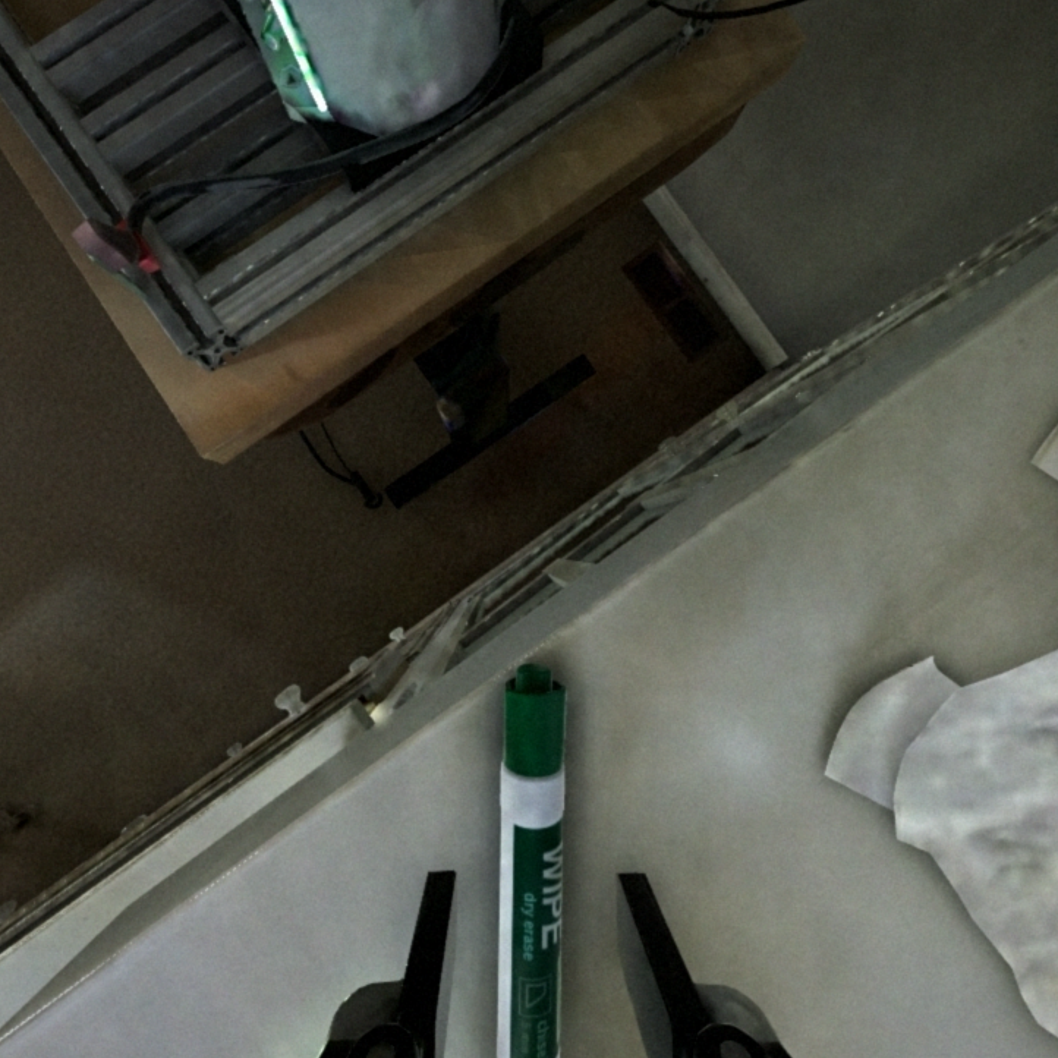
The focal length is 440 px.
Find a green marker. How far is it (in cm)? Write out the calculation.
Location: (520, 1013)
Edges: (499, 929), (561, 930)
Size in pixels = sqrt((561 - 499)**2 + (930 - 929)**2) = 62 px
True size ~ 1.7 cm
Depth = focal length * true size / size in pixels = 440 * 1.7 / 62 = 12.1 cm
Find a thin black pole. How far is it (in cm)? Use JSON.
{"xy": [3, 828], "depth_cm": 113.2}
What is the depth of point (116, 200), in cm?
32.2
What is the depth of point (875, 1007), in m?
0.134
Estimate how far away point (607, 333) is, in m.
1.226
